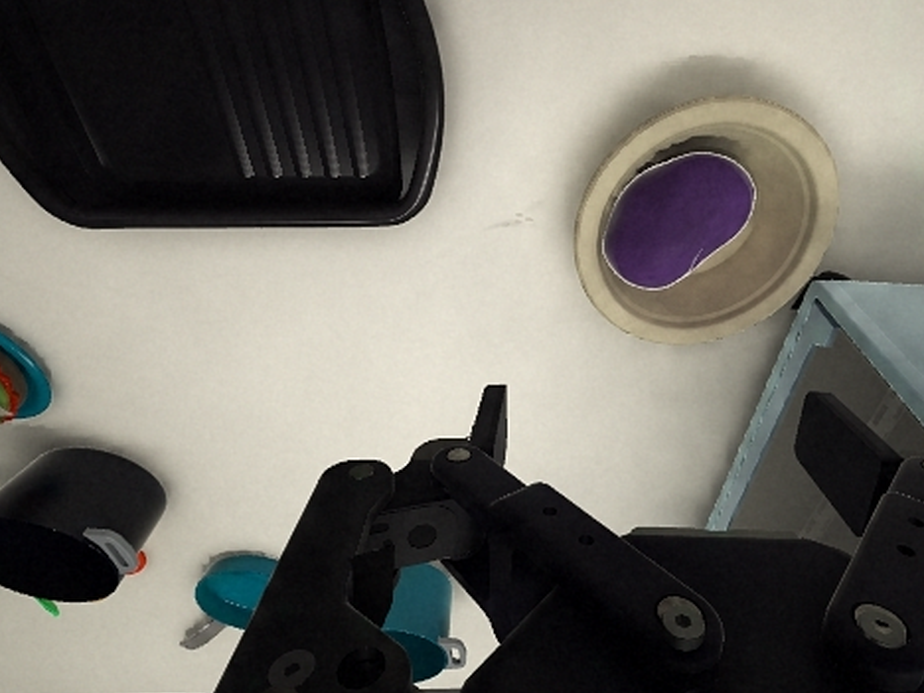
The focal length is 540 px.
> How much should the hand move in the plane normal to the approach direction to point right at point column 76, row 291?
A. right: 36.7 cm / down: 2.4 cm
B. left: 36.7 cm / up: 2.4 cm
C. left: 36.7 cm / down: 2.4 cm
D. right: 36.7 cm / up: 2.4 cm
C
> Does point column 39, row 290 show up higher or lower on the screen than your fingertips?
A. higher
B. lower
A
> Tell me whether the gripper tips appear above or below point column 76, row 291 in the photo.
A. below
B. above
A
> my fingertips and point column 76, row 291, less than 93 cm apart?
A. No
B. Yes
B
